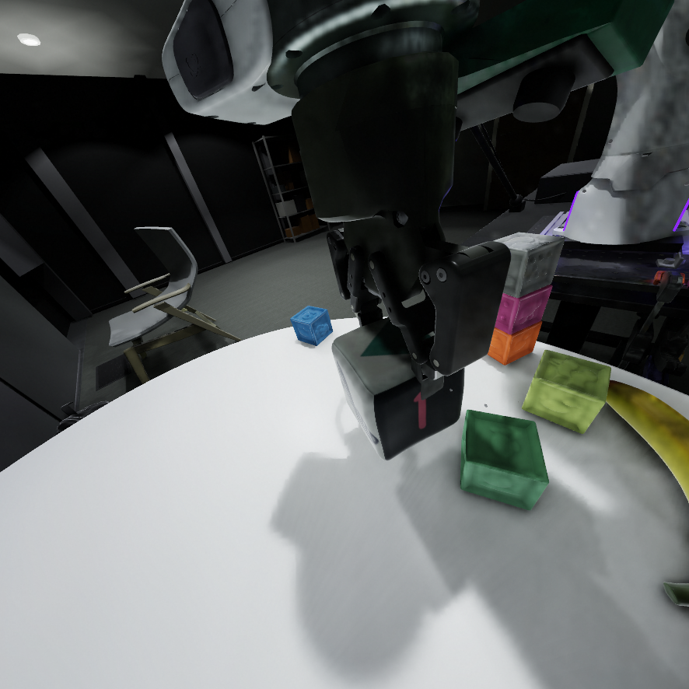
Along the camera's viewing axis, pixel (347, 414) is 32.3 centimetres out.
In terms of distance to the camera, between the white black cube at (356, 354) and the blue cube at (308, 321) the larger belongs to the blue cube.
As the crow flies, pixel (261, 340) to the light green cube at (581, 383) is 50.7 centimetres.
